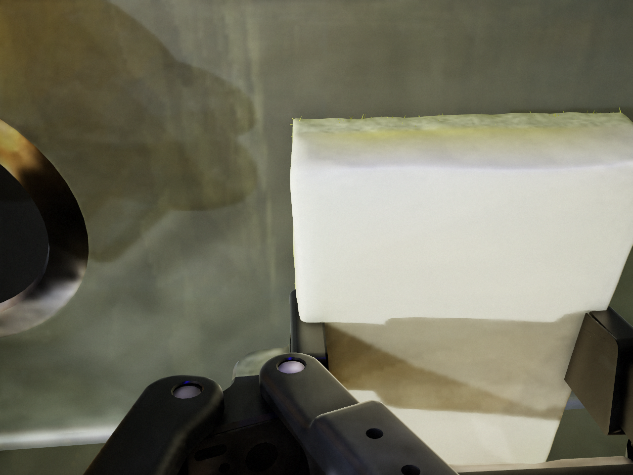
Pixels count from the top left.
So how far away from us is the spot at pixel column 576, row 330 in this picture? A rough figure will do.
Around 15cm
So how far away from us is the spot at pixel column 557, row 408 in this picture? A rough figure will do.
Around 17cm
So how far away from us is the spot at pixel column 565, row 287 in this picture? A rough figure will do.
Around 14cm
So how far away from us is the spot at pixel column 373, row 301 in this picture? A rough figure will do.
Around 14cm
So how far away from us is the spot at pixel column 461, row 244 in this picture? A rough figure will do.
Around 13cm
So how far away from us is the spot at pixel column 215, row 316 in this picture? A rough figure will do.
Around 23cm
